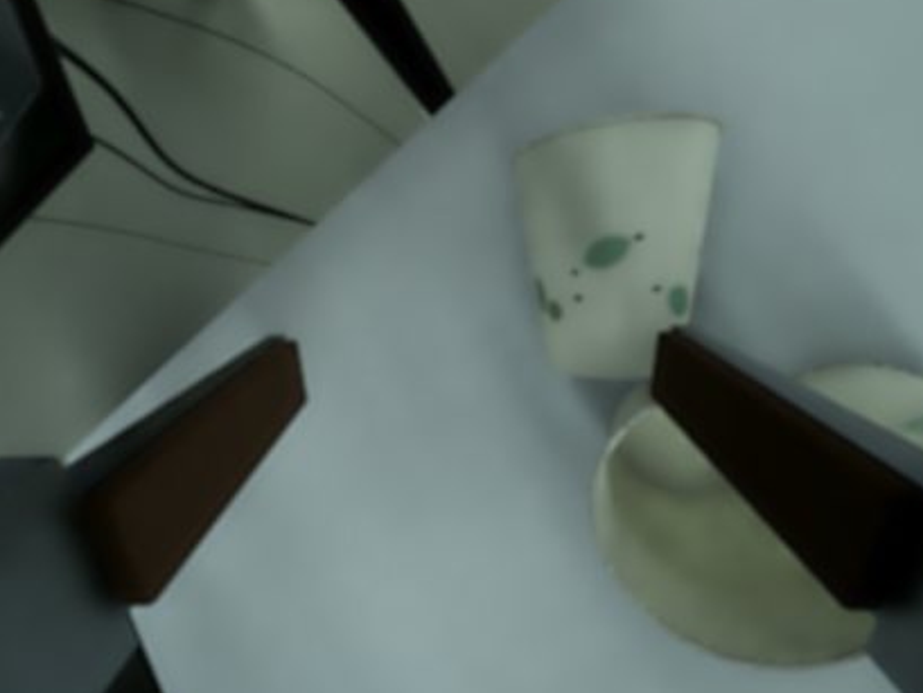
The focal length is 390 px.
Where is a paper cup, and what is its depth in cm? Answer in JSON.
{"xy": [594, 253], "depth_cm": 13.0}
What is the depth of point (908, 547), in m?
0.037
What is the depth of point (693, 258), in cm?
13.3
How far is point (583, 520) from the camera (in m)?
0.193
